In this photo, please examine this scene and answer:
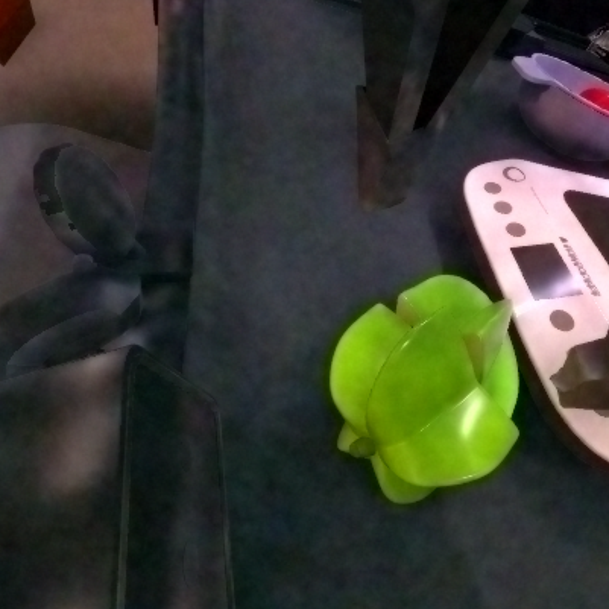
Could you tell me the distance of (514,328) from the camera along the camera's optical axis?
135 mm

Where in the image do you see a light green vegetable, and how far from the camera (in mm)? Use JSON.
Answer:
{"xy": [416, 403], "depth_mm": 91}

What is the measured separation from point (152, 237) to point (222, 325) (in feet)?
0.13

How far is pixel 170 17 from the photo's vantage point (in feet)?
0.84

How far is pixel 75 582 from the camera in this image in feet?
0.20

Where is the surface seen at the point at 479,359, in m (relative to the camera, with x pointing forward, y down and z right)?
(0.098, 0.014, 0.048)

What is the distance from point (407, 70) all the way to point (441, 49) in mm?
25

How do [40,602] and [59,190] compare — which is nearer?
[40,602]

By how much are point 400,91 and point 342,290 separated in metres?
0.09

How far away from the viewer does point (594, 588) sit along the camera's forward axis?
0.11 m

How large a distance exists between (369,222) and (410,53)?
0.12 meters

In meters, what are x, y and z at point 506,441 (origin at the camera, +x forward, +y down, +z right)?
(0.092, 0.032, 0.051)

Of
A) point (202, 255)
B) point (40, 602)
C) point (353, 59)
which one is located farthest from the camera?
point (353, 59)

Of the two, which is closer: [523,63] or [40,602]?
[40,602]

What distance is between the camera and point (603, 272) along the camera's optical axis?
137 mm

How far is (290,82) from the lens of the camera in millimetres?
238

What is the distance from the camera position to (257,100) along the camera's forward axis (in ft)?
0.72

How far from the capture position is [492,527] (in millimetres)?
119
